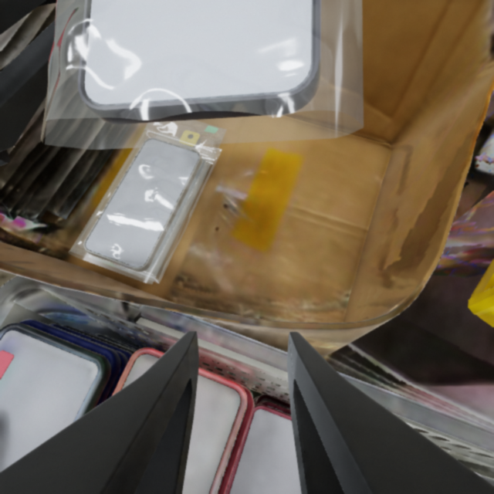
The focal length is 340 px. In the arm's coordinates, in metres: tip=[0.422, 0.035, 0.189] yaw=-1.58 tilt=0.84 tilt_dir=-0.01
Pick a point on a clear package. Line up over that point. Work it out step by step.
Clear package: at (145, 180)
Where the gripper would land: (243, 370)
Error right in the image ≈ -0.113 m
Error up in the image ≈ 0.204 m
Image right, in the arm's axes = (cos(yaw), sin(yaw)) = (cos(-1.58), sin(-1.58)) = (-0.009, -1.000)
Image up, in the arm's axes = (-sin(yaw), cos(yaw)) = (1.000, -0.009)
Move = error right · image right + error up · image up = -0.113 · (-0.009, -1.000) + 0.204 · (1.000, -0.009) = (0.205, 0.111) m
New position = tip + move = (0.422, 0.035) + (0.205, 0.111) = (0.627, 0.146) m
Distance to move = √(0.205² + 0.111²) = 0.233 m
Lined up already (within 0.02 m)? 0.233 ≥ 0.02, so no
